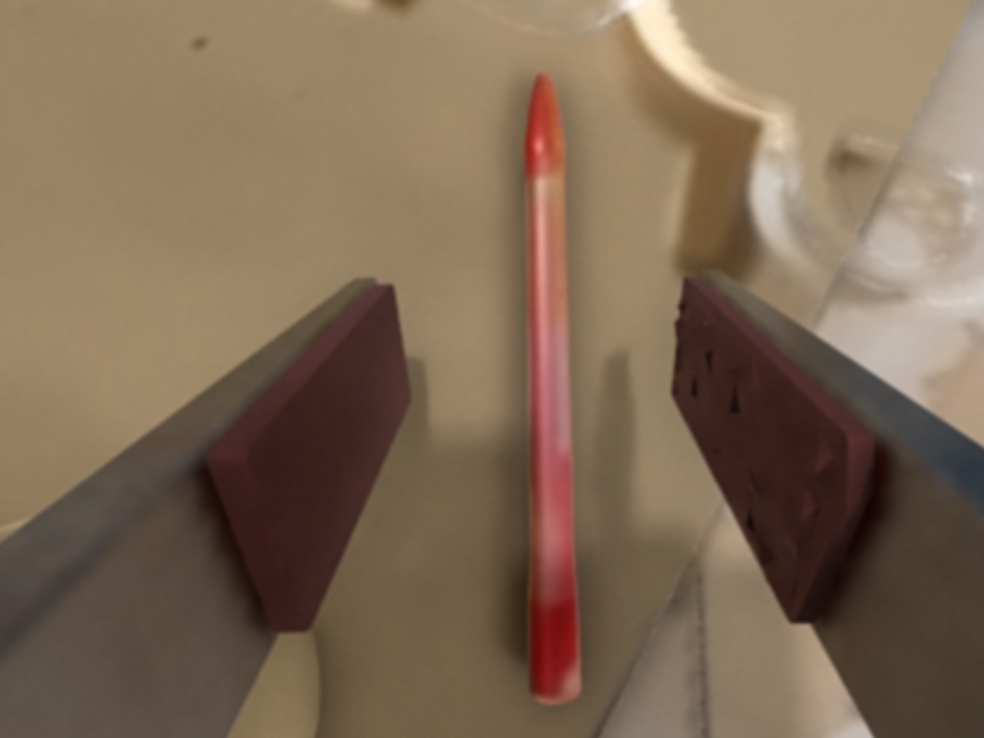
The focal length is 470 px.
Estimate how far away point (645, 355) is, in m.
0.121
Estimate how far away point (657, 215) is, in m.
0.124
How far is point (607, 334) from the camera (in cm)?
12.2
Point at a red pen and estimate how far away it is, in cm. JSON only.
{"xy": [547, 603], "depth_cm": 10.5}
